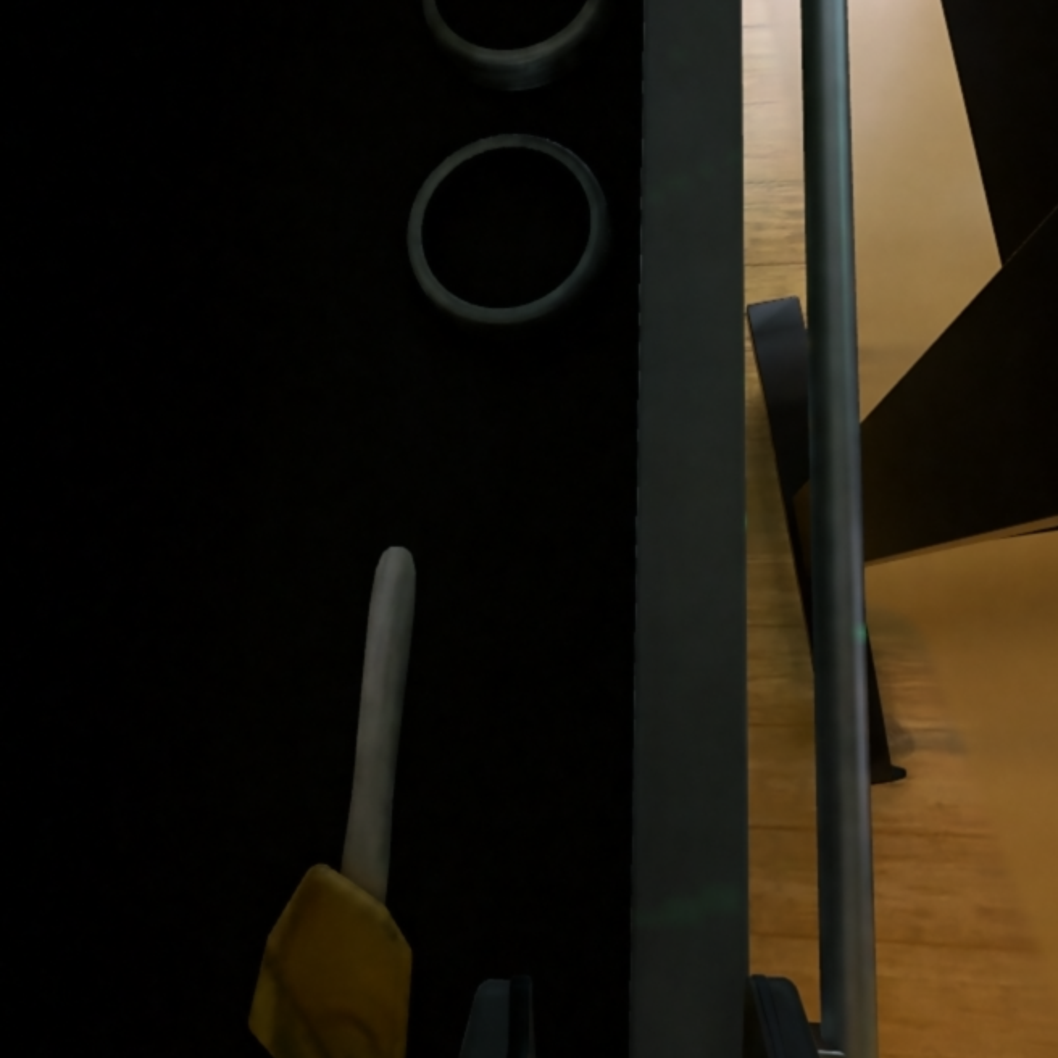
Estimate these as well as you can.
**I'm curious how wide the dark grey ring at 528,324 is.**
That'd be about 8.6 cm.

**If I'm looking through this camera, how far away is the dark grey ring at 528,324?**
28.6 cm from the camera.

